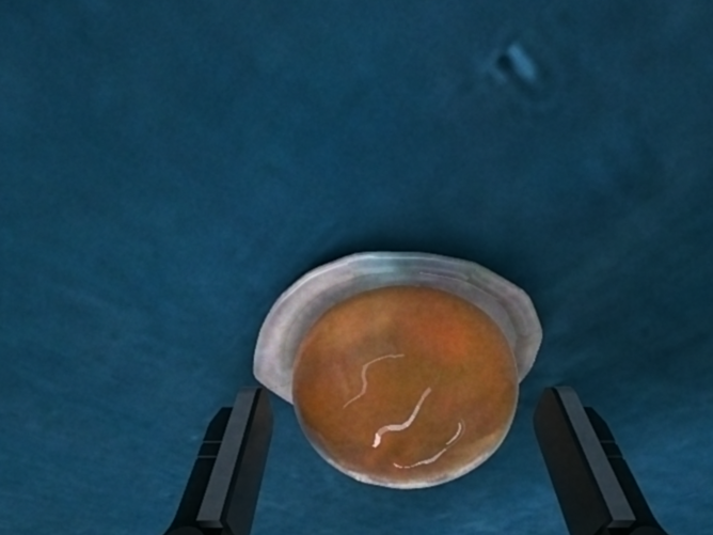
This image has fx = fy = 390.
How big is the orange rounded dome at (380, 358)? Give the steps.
Real size ≈ 7.7 cm
Edges: (266, 317), (516, 407)
Apparent size = √((516 - 266)² + (407 - 317)²) = 266 px
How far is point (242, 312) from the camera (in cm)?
13.4
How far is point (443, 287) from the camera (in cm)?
11.7
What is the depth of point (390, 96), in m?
0.091
